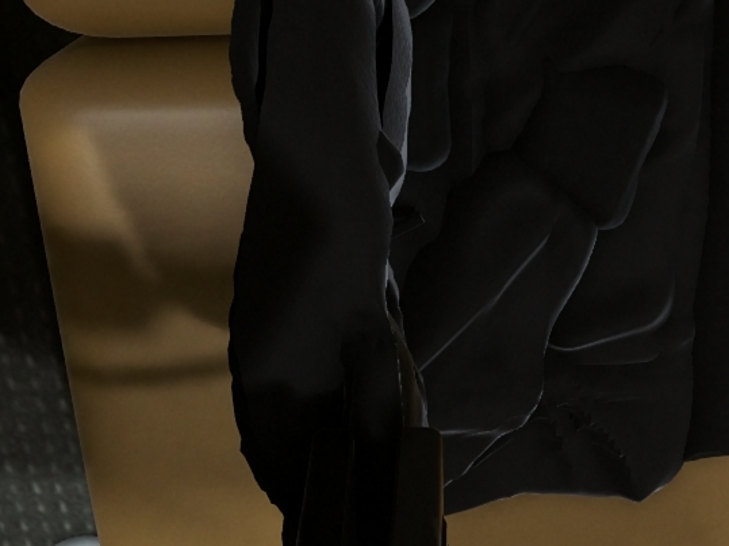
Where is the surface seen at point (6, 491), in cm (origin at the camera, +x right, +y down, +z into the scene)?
(-40.3, 24.6, 110.9)

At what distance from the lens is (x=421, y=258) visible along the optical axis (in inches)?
15.60

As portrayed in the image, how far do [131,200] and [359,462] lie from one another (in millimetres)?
298

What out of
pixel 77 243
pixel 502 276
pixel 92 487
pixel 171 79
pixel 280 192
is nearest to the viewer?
pixel 280 192

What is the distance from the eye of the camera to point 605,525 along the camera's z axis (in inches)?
19.07

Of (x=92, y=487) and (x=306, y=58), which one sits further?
(x=92, y=487)

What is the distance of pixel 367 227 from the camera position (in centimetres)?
15.5

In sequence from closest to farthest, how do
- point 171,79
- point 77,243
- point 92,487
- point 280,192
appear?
point 280,192 → point 171,79 → point 77,243 → point 92,487

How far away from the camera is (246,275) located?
0.485ft

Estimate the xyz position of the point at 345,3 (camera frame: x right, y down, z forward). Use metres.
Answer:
(-0.003, -0.045, 0.158)

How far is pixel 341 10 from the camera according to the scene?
15.7 centimetres

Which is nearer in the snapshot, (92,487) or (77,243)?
(77,243)

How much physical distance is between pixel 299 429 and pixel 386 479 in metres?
0.02

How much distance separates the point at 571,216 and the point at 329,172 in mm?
248

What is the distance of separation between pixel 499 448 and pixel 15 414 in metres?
0.75

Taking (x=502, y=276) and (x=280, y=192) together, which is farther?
(x=502, y=276)

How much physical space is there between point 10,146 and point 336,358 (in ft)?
2.73

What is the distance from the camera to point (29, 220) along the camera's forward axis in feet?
3.11

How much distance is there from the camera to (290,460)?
6.21 inches

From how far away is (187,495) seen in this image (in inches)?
19.52

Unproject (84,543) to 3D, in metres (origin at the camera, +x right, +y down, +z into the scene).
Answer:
(-0.317, 0.308, 1.115)

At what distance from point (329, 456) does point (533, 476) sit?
332 mm

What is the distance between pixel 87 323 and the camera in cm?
46.0
